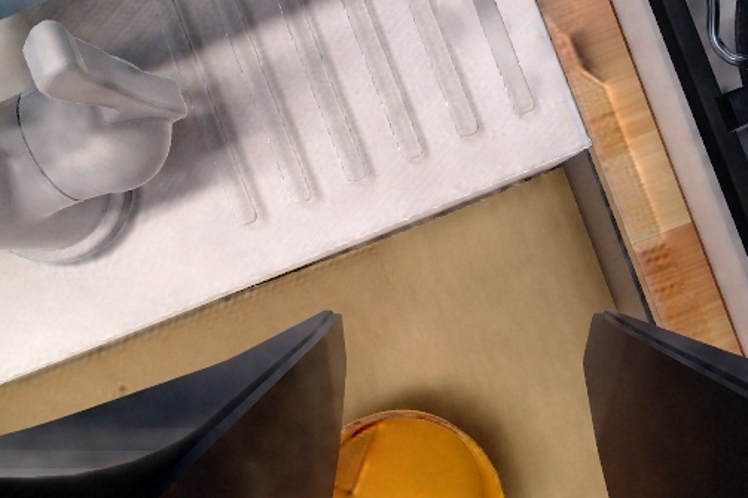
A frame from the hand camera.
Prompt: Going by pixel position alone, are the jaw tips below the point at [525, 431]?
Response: no

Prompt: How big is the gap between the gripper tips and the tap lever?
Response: about 128 millimeters

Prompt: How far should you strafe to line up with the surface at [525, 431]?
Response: 37 millimeters right

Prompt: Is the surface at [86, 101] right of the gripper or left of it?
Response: left

